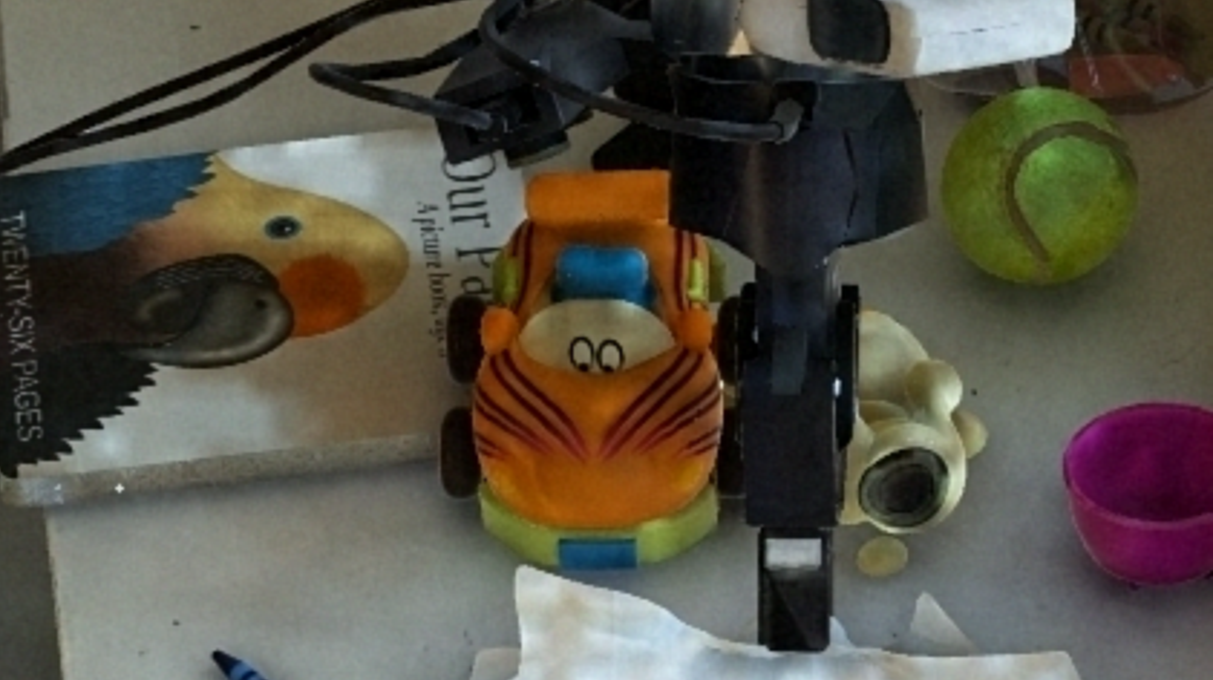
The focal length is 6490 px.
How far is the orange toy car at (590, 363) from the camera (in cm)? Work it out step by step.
Real span ≈ 12.7 cm
Edges: (590, 173), (590, 570)
Span in pixels = 570 − 173 = 397 px
Distance from the camera = focal length × real span / span in pixels = 6490 × 12.7 / 397 = 207.6 cm
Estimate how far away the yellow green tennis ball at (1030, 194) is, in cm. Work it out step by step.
Real span ≈ 6.3 cm
Edges: (968, 257), (1108, 117)
Span in pixels = √((1108 − 968)² + (257 − 117)²) = 198 px
Distance from the camera = focal length × real span / span in pixels = 6490 × 6.3 / 198 = 206.5 cm
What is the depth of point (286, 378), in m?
2.101
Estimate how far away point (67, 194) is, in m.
2.183
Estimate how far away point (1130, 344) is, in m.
2.093
